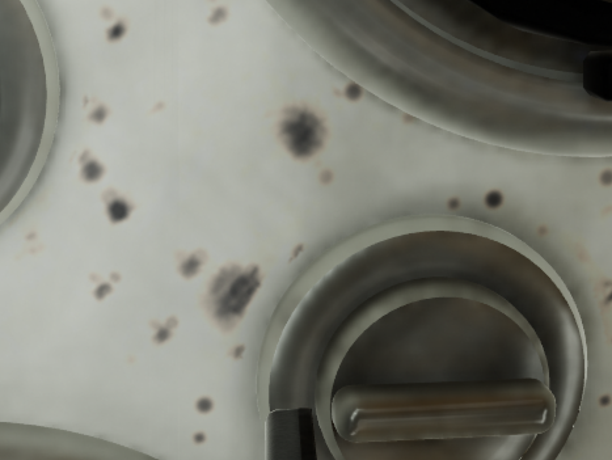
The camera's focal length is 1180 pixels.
- camera range to the surface at (262, 203): 0.18 m
- distance camera to the surface at (519, 173): 0.18 m
- the surface at (299, 273) camera range: 0.18 m
